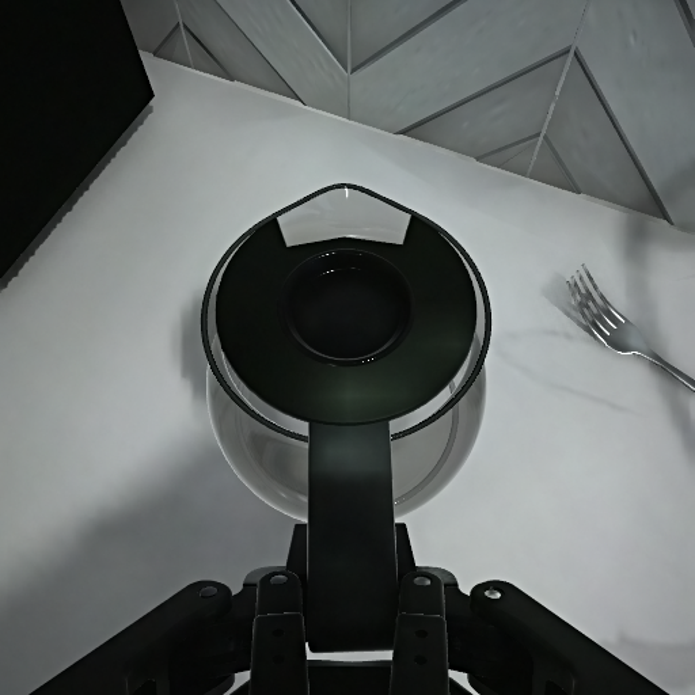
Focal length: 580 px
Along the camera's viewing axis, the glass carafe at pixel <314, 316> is 20.2 cm out.
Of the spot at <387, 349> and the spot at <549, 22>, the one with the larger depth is the spot at <549, 22>.
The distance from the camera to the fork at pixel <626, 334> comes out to 37.6 cm.
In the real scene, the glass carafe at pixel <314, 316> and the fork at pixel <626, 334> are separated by 25.8 cm, point to point.
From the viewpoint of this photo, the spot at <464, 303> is 20.0 cm away.
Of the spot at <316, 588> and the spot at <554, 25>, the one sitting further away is the spot at <554, 25>.
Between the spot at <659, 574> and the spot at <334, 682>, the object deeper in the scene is the spot at <659, 574>.
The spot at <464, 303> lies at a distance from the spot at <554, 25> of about 23.7 cm.
